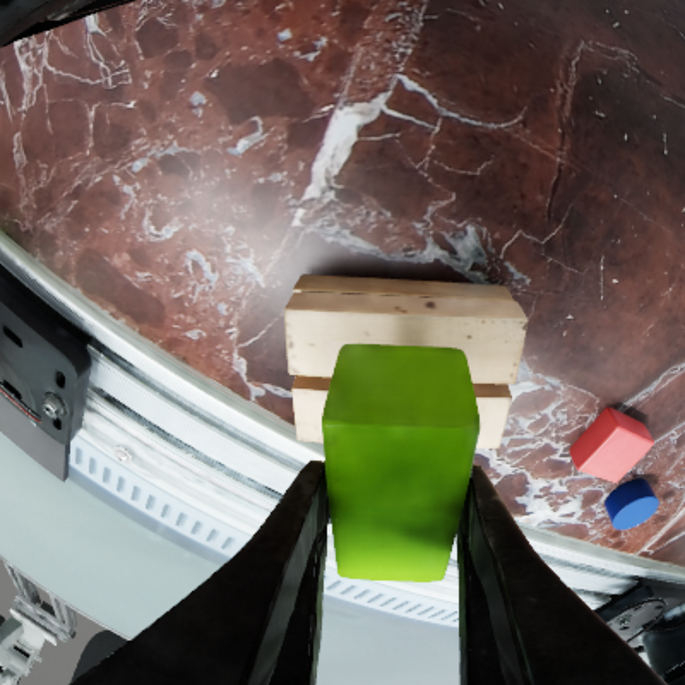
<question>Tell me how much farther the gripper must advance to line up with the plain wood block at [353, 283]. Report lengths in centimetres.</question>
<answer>About 6.6 cm</answer>
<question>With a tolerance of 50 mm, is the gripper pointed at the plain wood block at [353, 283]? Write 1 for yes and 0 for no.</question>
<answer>1</answer>
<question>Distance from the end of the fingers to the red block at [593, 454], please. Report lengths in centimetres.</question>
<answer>About 11.7 cm</answer>
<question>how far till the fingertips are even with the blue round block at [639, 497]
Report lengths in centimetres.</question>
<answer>About 4.9 cm</answer>
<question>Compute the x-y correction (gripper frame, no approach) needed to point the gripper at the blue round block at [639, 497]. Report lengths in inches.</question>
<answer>Right: 5.2 in; down: 3.8 in</answer>
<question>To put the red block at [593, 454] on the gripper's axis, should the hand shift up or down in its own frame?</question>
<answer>Down</answer>
